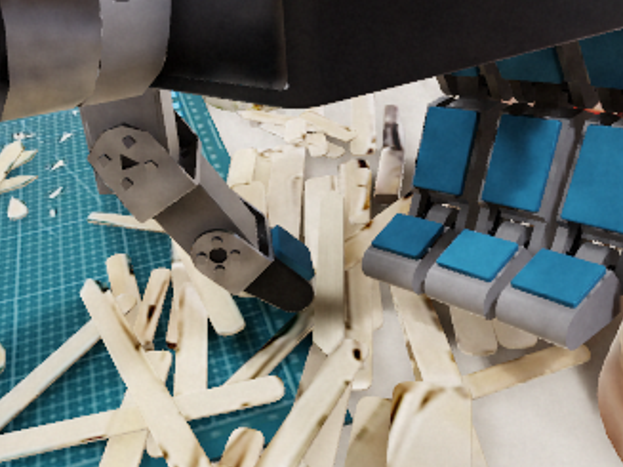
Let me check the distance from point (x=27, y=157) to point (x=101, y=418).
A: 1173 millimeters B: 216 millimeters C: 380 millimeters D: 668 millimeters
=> B
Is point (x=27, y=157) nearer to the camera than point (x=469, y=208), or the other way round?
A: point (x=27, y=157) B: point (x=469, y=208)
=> B
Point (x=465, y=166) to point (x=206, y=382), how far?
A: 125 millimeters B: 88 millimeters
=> A
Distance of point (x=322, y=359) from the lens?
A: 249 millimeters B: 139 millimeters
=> A
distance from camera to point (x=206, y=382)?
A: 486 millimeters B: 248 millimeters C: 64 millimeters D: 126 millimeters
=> B
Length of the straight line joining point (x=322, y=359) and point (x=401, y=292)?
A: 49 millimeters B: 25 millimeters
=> A
